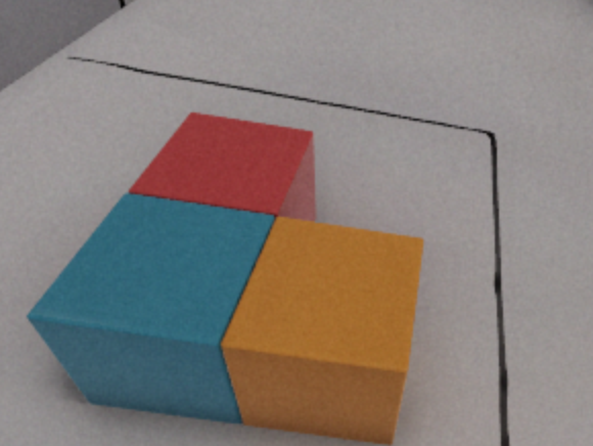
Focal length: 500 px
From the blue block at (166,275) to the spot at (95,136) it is 129 millimetres.
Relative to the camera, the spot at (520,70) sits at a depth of 274 millimetres.
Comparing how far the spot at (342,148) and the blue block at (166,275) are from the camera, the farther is the spot at (342,148).
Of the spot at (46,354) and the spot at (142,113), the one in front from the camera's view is the spot at (46,354).
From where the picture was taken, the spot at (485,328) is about 154 millimetres away.
